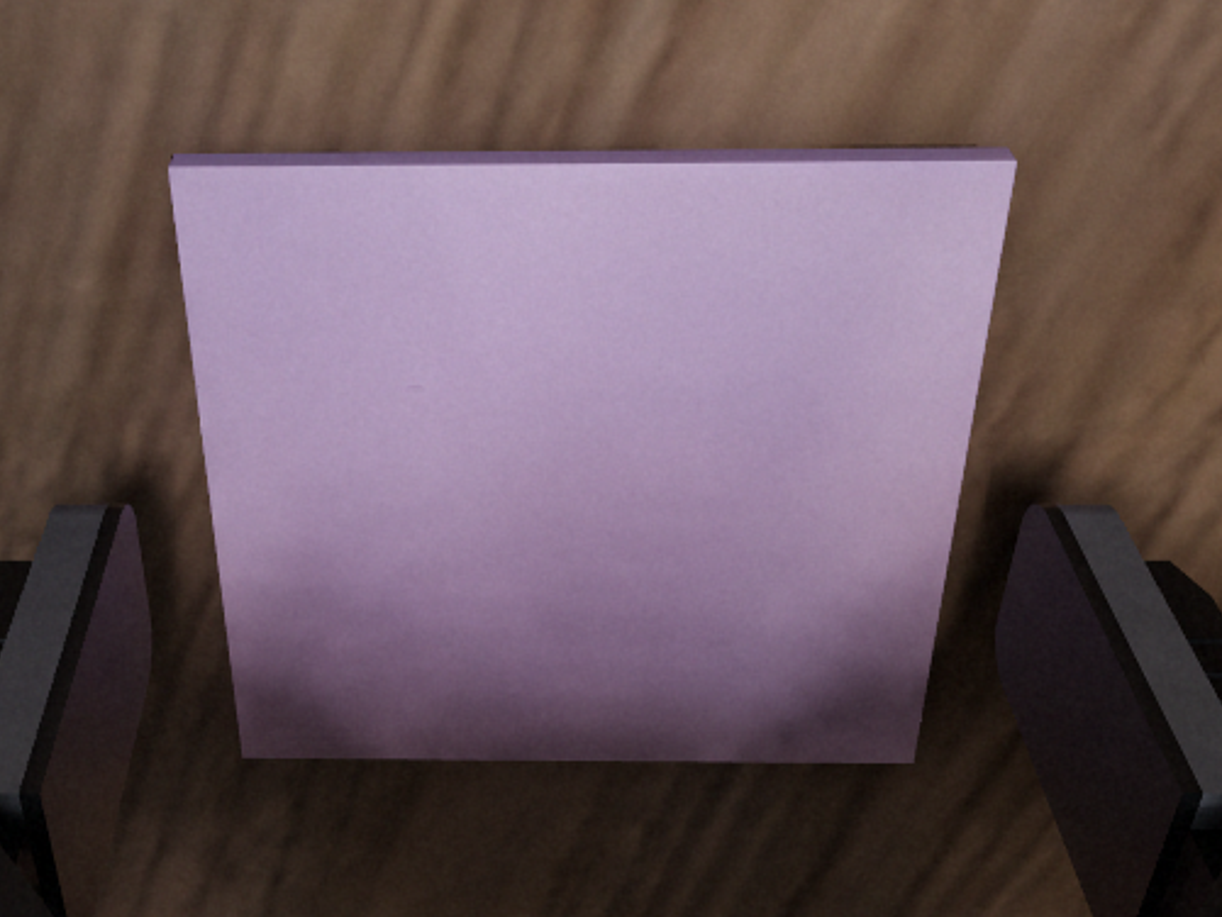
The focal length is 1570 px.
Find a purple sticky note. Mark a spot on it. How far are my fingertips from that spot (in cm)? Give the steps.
Where the fingertips would meet: pixel (573, 534), depth ≈ 15.9 cm
Purple sticky note: pixel (759, 476), depth ≈ 15.9 cm
Forward = object depth - fingertip depth = 15.9 - 15.9 = 0.0 cm
Right of the fingertips ≈ 1.9 cm
Down from the fingertips ≈ -0.6 cm
Straight-line distance = √(forward² + right² + down²) = √(0.0² + 1.9² + (-0.6)²) = 2.0 cm
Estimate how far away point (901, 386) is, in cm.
15.3
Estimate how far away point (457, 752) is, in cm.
18.2
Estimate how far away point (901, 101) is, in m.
0.14
